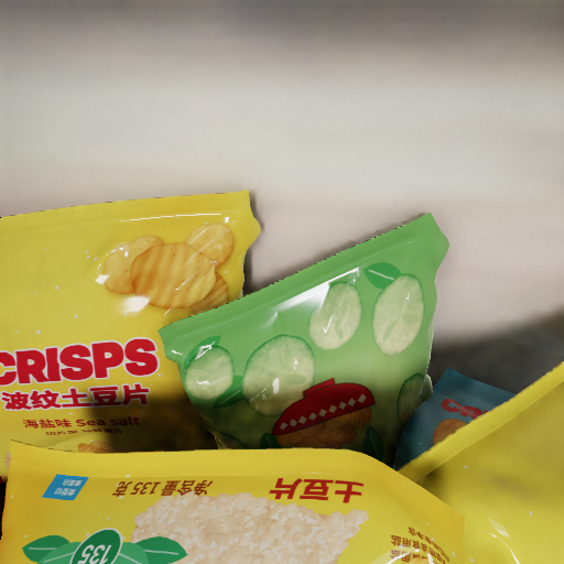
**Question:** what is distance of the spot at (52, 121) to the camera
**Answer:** approximately 11.6 inches

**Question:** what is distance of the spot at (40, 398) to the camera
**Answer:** approximately 11.1 inches

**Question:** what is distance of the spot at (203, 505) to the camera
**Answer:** approximately 7.3 inches

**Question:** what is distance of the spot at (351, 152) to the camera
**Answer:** approximately 10.9 inches

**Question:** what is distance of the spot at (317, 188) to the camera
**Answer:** approximately 11.5 inches

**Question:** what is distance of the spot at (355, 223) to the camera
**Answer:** approximately 11.7 inches

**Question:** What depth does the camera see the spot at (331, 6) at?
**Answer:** approximately 9.6 inches

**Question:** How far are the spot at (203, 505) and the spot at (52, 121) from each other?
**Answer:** approximately 8.4 inches

